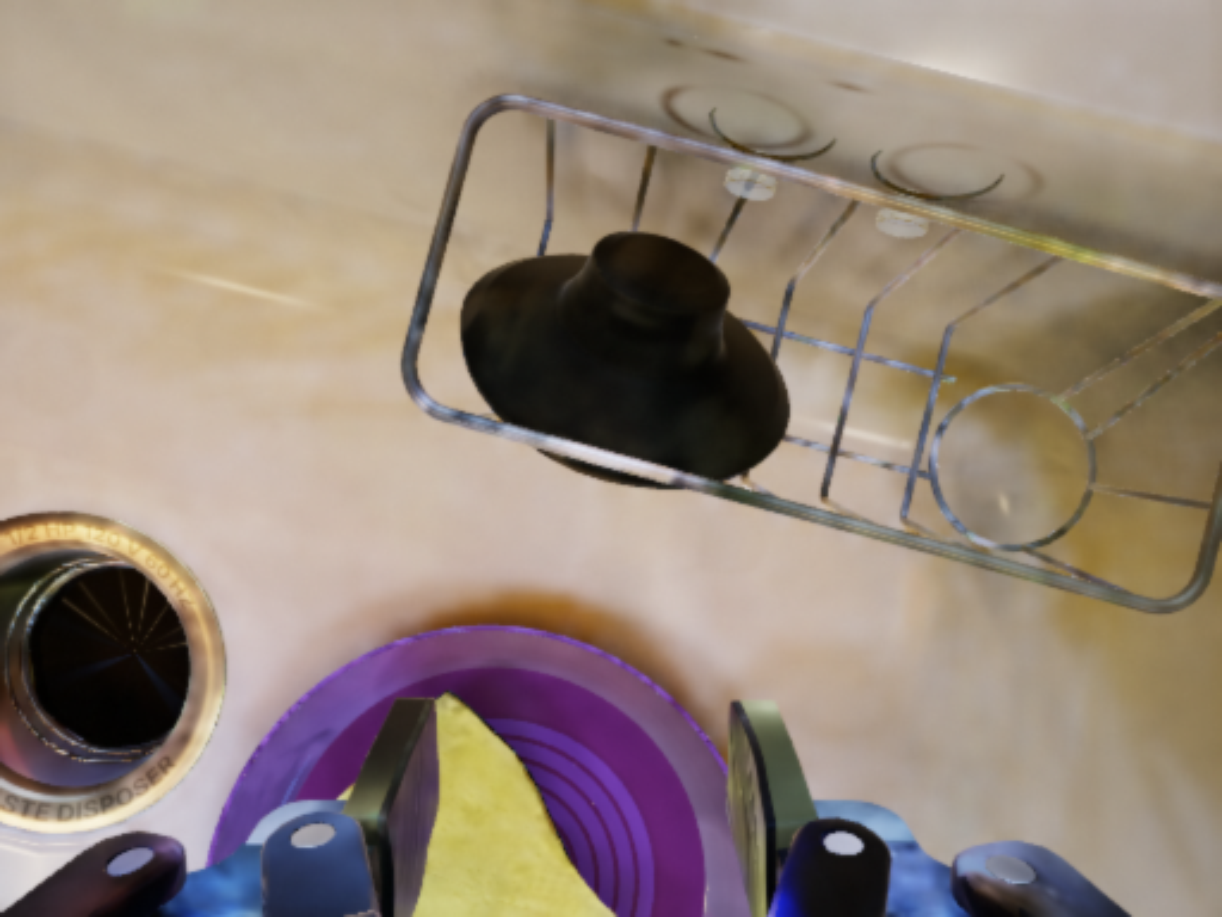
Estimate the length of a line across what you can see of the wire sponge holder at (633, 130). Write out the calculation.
Actual size ≈ 7.1 cm
Edges: (791, 518), (880, 189)
Apparent size = √((880 - 791)² + (518 - 189)²) = 341 px
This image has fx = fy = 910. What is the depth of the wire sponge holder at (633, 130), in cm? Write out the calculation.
Distance from the camera = focal length · actual size / apparent size = 910 · 7.1 / 341 = 18.9 cm
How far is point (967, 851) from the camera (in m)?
0.11
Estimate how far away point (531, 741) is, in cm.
32.7
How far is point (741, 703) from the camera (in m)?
0.15
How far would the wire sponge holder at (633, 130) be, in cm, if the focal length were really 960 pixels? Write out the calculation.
Distance from the camera = focal length · actual size / apparent size = 960 · 7.1 / 341 = 20.0 cm
